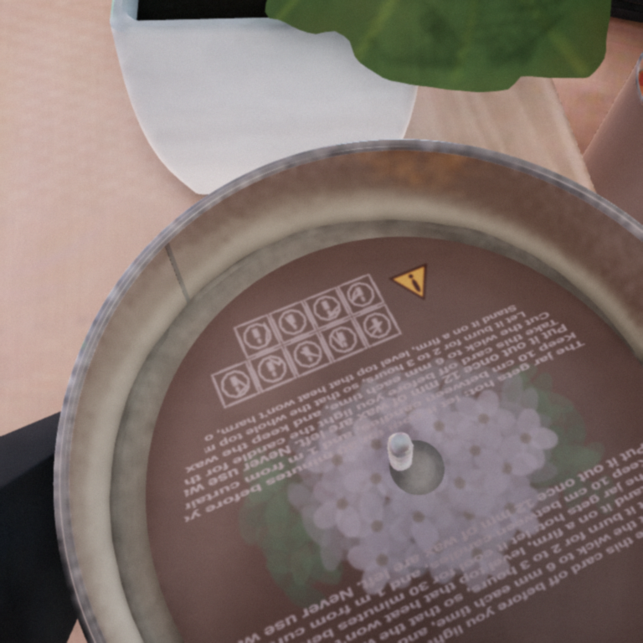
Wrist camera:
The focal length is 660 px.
<question>Which of the spot at pixel x=317, y=623 and the spot at pixel x=271, y=90 is at the front, depth-wise?
a: the spot at pixel x=271, y=90
b: the spot at pixel x=317, y=623</question>
<answer>b: the spot at pixel x=317, y=623</answer>
<question>The spot at pixel x=388, y=178 — depth?
a: 4in
b: 2in</question>
<answer>a: 4in</answer>
<question>Which of these is closer to the viewer: the spot at pixel x=320, y=23 or the spot at pixel x=110, y=115?
a: the spot at pixel x=110, y=115
b: the spot at pixel x=320, y=23</question>
<answer>b: the spot at pixel x=320, y=23</answer>
